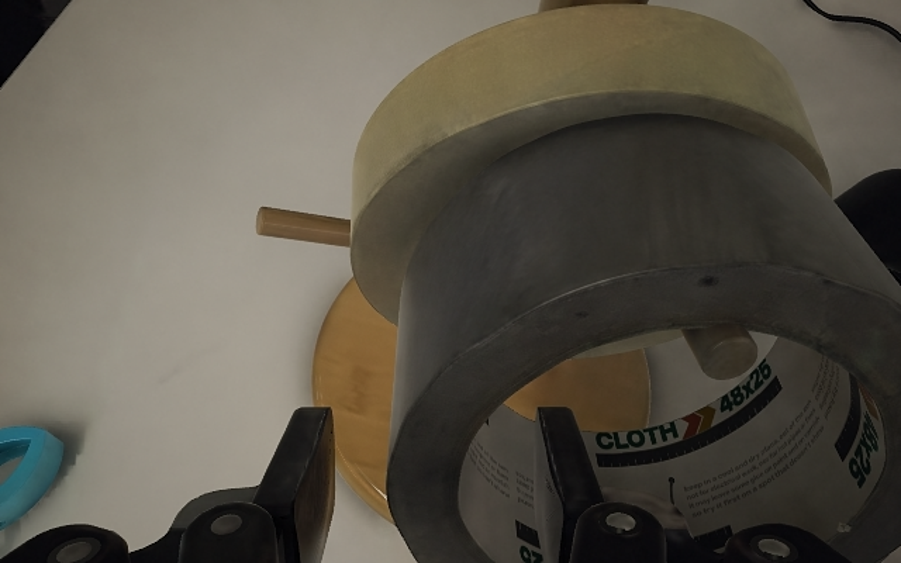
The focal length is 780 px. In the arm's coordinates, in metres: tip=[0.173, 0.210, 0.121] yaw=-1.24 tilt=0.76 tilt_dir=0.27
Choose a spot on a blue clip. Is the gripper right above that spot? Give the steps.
Blue clip: at (33, 466)
Spot straight below the gripper: (426, 474)
Gap right in the picture ≈ -0.162 m
Gap up in the picture ≈ 0.040 m
Picture right, in the arm's axes = (cos(yaw), sin(yaw)) = (cos(-1.24), sin(-1.24)) = (0.325, -0.946)
Picture up, in the arm's axes = (-sin(yaw), cos(yaw)) = (0.946, 0.325)
Move = gap right * picture right + gap up * picture up = -0.162 * (0.325, -0.946) + 0.040 * (0.946, 0.325) = (-0.015, 0.166) m
Target = tip + move = (0.173, 0.210) + (-0.015, 0.166) = (0.158, 0.376) m
Distance to move = sqrt((-0.015)^2 + 0.166^2) = 0.167 m
Lined up (within 0.02 m)? 0.167 >= 0.02, so no
